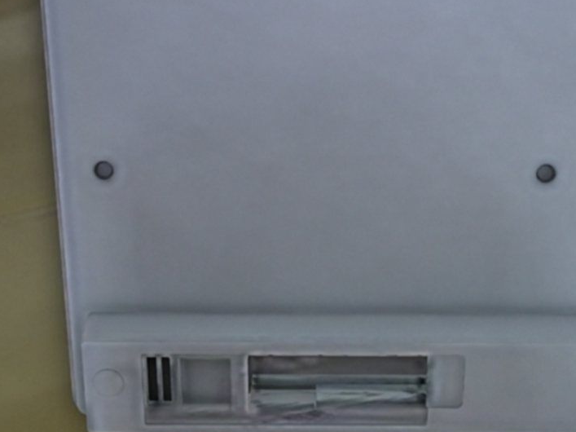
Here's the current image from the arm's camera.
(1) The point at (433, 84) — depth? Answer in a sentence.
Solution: From the viewpoint of this photo, the point at (433, 84) is 19.2 cm away.
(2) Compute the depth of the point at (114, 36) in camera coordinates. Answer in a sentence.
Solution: As far as I can tell, the point at (114, 36) is 19.2 cm from the camera.
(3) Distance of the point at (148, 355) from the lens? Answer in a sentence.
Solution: Looking through the camera, the point at (148, 355) is about 20.3 cm away.
